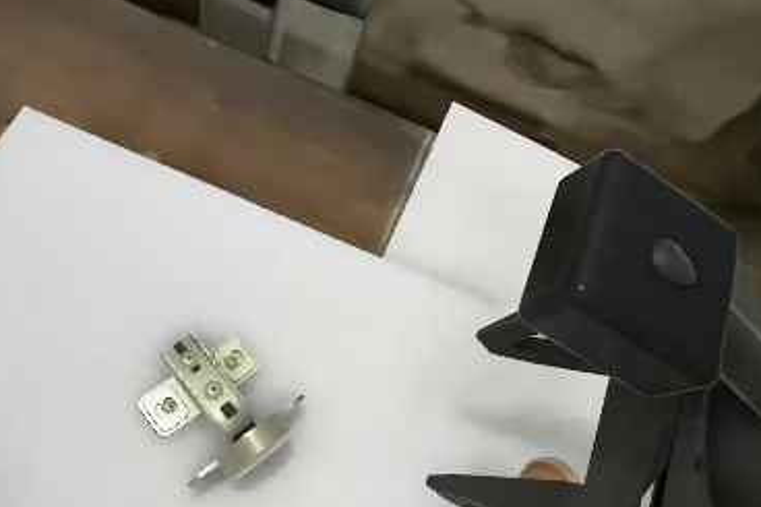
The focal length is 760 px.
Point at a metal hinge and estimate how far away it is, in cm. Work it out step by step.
Location: (203, 394)
Edges: (181, 341), (259, 463)
Span in pixels = √((259 - 181)² + (463 - 341)²) = 145 px
Actual span ≈ 6.5 cm
Depth = focal length · actual span / span in pixels = 760 · 6.5 / 145 = 34.1 cm
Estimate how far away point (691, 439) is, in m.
0.201
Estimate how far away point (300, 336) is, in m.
0.368
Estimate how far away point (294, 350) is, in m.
0.364
